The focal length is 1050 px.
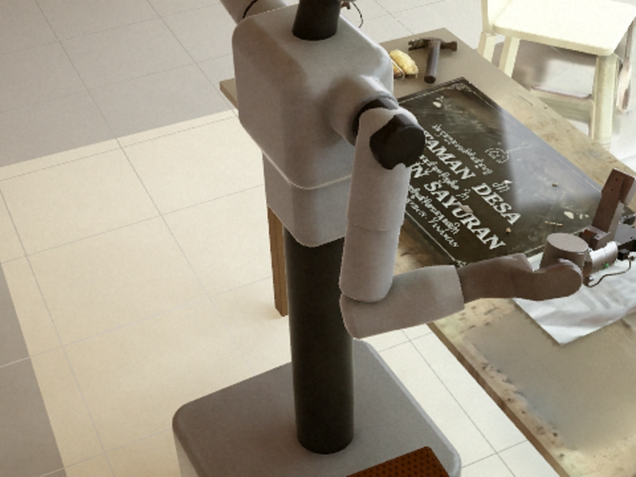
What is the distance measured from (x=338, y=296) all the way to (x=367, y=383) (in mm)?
494

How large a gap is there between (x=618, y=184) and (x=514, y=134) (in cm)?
63.8

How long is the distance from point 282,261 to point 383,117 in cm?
135.4

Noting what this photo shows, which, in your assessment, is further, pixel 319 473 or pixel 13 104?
pixel 13 104

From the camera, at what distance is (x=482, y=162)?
88.04 inches

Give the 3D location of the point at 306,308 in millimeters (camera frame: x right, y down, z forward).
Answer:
(-21, 132, 2002)

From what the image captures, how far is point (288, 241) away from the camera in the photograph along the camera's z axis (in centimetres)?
193.0

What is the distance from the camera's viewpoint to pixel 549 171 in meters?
2.20

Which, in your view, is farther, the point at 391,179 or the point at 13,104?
the point at 13,104

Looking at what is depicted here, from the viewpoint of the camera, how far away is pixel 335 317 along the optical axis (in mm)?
2021

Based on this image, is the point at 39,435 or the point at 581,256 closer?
the point at 581,256

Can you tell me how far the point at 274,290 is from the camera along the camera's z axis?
296.2 cm

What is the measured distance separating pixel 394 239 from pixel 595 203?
0.66m

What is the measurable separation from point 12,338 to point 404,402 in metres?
1.20

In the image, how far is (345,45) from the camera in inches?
65.28

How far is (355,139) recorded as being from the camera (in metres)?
1.60

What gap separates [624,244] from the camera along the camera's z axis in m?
1.76

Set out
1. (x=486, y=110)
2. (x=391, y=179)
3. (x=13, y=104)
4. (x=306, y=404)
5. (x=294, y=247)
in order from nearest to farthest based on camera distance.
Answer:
1. (x=391, y=179)
2. (x=294, y=247)
3. (x=306, y=404)
4. (x=486, y=110)
5. (x=13, y=104)

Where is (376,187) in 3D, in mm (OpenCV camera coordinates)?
(88, -76, 1570)

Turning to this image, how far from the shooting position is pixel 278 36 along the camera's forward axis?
66.44 inches

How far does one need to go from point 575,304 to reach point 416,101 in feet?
2.38

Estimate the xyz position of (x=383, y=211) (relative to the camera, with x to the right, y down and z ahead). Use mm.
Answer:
(99, -41, 1586)

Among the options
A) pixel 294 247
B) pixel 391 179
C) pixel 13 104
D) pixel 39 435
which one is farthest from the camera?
pixel 13 104
